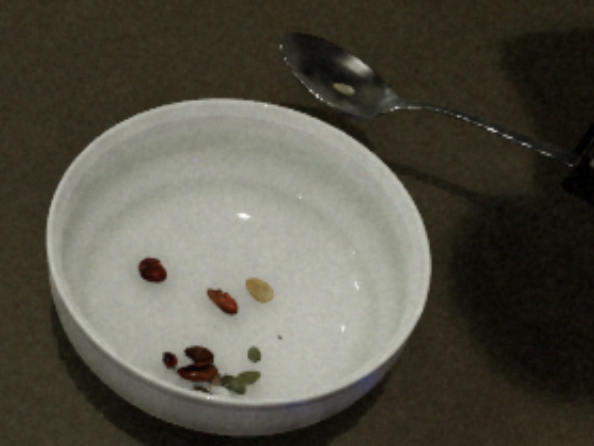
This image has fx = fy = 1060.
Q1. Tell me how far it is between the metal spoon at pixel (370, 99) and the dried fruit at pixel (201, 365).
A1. 6.5 inches

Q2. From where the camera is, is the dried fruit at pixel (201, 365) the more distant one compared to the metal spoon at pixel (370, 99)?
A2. no

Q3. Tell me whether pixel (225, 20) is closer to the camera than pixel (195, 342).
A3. no

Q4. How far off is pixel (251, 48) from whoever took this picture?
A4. 24.8 inches

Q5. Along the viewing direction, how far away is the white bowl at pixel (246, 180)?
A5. 20.6 inches

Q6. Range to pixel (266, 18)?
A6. 25.5 inches

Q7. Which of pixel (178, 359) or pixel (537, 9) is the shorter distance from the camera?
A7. pixel (178, 359)

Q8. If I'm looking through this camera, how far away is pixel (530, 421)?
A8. 19.6 inches

